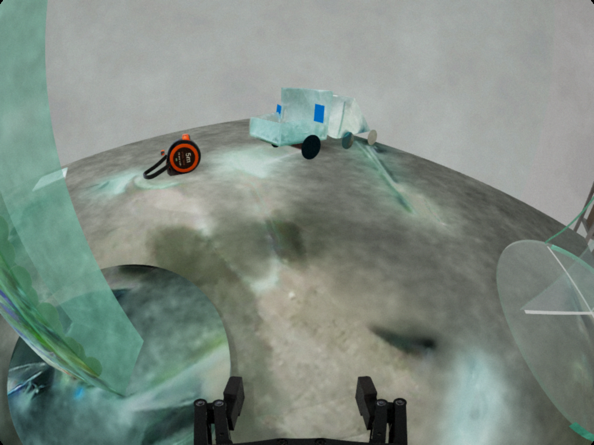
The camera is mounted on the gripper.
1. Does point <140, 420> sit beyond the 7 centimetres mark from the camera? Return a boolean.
true
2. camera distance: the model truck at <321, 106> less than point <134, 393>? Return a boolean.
false
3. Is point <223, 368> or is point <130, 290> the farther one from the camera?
point <130, 290>
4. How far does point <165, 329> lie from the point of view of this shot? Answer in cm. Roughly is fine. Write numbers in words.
sixteen centimetres
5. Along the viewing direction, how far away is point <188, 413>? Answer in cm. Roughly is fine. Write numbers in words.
eleven centimetres
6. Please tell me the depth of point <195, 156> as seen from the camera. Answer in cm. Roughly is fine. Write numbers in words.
forty-three centimetres
